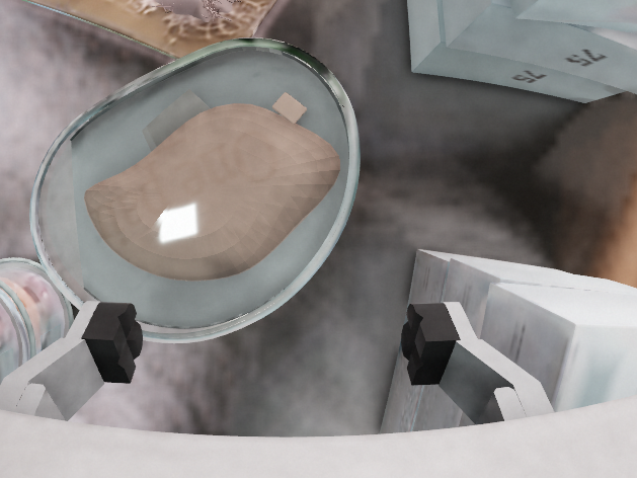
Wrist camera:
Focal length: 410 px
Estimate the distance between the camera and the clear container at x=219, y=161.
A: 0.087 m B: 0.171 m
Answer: B: 0.171 m
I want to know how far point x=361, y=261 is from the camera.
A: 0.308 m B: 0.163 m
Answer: A: 0.308 m
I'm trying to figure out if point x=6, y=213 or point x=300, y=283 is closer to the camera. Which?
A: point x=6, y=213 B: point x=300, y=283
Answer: B: point x=300, y=283
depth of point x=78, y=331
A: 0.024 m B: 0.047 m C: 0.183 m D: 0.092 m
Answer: D: 0.092 m
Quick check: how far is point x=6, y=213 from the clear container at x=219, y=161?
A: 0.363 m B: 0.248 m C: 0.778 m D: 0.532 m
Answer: B: 0.248 m
